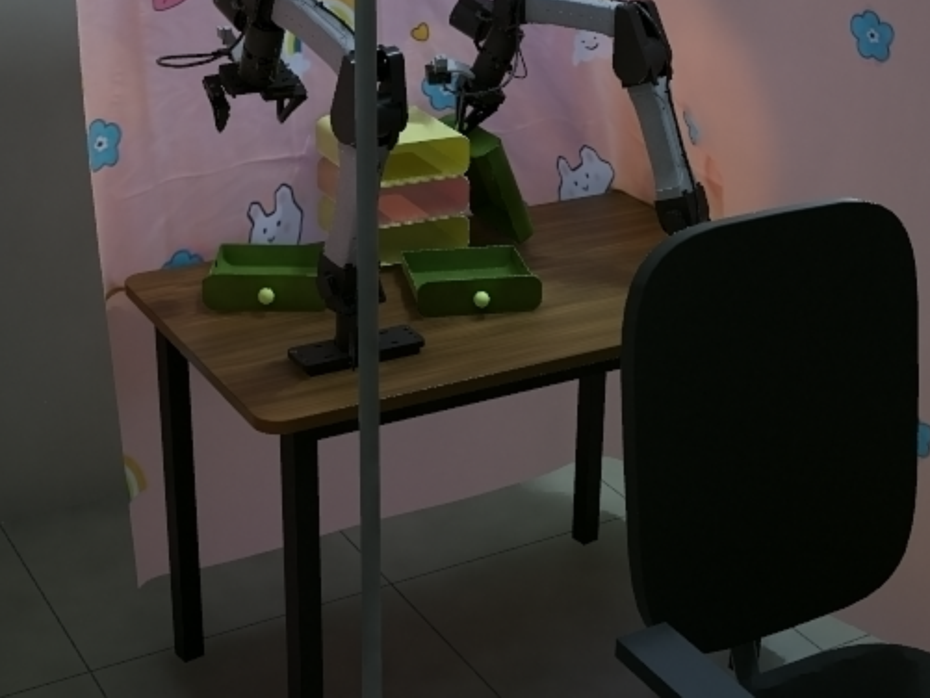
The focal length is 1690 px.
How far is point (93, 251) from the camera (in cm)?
339.5
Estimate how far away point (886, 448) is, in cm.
225.2
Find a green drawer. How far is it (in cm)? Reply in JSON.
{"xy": [492, 205], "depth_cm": 312.1}
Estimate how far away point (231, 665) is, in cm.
305.7
